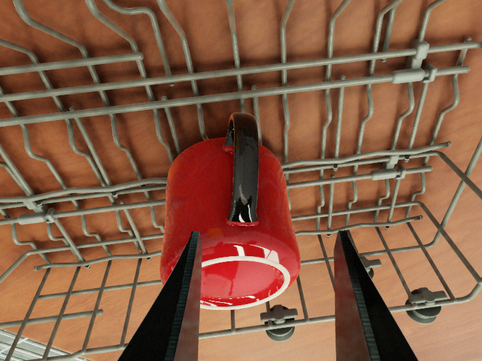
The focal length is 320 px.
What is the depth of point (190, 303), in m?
0.100
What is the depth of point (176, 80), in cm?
19.4
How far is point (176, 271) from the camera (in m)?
0.104
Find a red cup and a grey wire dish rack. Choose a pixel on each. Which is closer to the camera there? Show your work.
Red cup: pixel (256, 236), depth: about 16.6 cm
Grey wire dish rack: pixel (417, 308), depth: about 25.3 cm
Depths: 16.6 < 25.3
Closer: red cup
